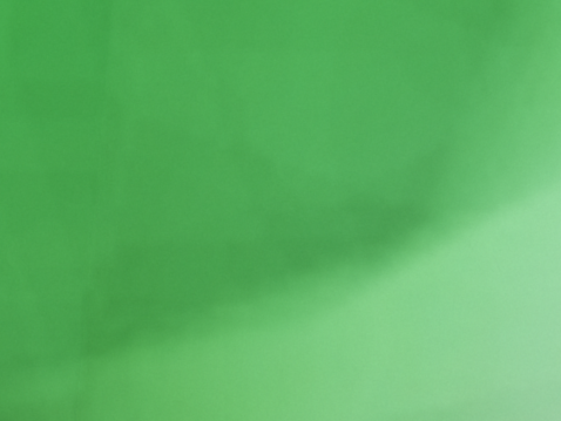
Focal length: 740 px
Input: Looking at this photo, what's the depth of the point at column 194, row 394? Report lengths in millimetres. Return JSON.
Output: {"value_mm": 35}
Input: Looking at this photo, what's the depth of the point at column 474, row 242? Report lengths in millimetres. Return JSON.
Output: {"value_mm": 34}
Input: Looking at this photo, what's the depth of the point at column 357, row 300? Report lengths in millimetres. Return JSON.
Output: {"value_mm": 34}
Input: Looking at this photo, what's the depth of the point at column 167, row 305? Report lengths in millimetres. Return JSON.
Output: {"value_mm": 32}
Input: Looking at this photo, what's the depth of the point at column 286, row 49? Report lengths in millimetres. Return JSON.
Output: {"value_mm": 27}
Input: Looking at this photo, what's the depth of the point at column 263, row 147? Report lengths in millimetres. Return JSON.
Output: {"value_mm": 29}
